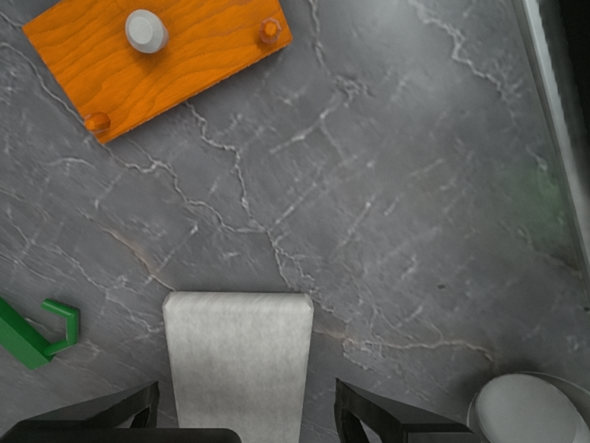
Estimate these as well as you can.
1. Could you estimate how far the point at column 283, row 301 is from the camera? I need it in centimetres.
15.0 centimetres.
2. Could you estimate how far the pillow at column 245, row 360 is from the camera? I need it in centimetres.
15.9 centimetres.
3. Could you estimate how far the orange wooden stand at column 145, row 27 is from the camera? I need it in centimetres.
7.9 centimetres.
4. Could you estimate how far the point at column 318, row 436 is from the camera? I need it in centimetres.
21.5 centimetres.
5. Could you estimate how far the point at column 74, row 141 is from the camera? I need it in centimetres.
11.7 centimetres.
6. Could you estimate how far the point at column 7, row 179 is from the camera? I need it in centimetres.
12.0 centimetres.
